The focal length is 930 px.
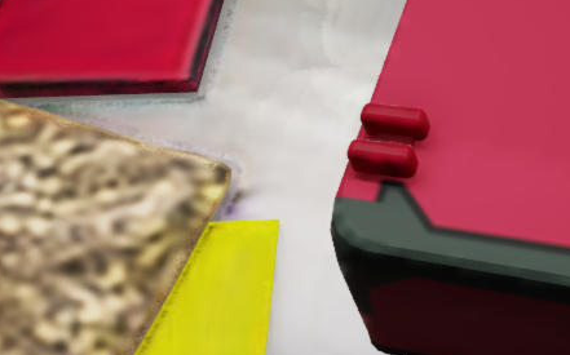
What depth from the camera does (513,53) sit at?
168 mm

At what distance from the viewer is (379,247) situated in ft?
0.507

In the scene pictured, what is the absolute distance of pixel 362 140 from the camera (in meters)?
0.161

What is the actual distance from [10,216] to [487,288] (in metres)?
0.226

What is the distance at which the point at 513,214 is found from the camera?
5.91 inches

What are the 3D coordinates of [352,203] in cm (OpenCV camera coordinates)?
(1.2, 0.4, 16.0)

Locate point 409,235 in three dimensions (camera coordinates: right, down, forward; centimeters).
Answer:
(2.1, 1.0, 15.4)

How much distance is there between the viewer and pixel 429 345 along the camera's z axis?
17.9 centimetres

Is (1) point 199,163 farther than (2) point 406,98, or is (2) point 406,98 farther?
(1) point 199,163

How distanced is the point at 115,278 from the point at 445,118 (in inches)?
7.37

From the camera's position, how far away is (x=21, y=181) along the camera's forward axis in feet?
1.144

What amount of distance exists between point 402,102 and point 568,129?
0.030 meters

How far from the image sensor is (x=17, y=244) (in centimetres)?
32.5

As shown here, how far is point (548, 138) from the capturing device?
15.6 centimetres

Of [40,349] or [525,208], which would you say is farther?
[40,349]

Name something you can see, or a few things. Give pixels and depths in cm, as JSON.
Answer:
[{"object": "red flat block", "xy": [124, 20], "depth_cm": 39.8}]

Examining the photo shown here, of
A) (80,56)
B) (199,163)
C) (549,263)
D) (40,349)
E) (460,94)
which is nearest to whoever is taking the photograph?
(549,263)

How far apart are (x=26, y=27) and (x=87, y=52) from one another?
0.040m
